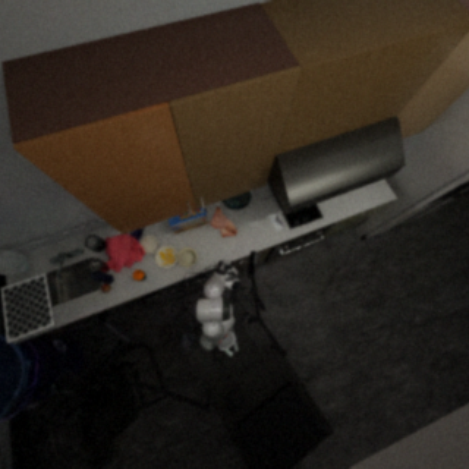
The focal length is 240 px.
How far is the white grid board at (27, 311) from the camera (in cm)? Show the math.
Real size: about 38.8 cm
Edges: (22, 281), (31, 333)
Size in the image = sqrt((31 - 22)^2 + (333 - 281)^2) = 53 px
Distance from the camera = focal length * real size / size in the image = 240 * 38.8 / 53 = 175.7 cm
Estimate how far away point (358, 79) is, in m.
0.960
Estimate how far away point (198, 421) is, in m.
2.263
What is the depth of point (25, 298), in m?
1.743
